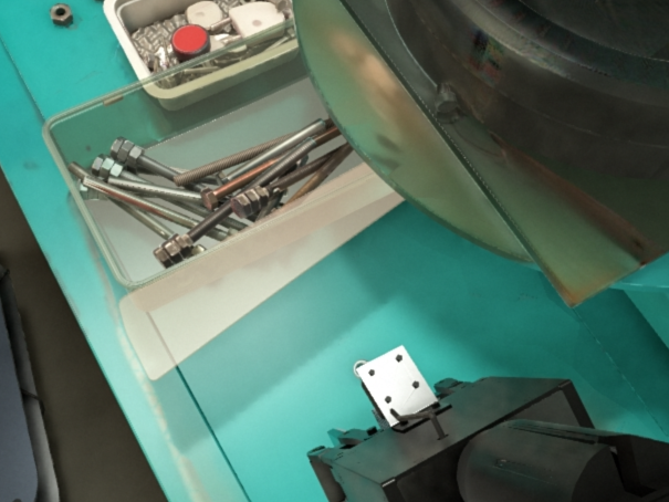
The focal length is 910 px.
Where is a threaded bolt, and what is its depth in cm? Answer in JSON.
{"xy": [179, 182], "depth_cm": 69.7}
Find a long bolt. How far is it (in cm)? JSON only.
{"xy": [170, 258], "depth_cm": 67.1}
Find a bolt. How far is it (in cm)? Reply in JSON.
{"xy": [171, 217], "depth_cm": 69.2}
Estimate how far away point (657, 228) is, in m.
0.572
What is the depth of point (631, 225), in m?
0.573
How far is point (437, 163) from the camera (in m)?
0.597
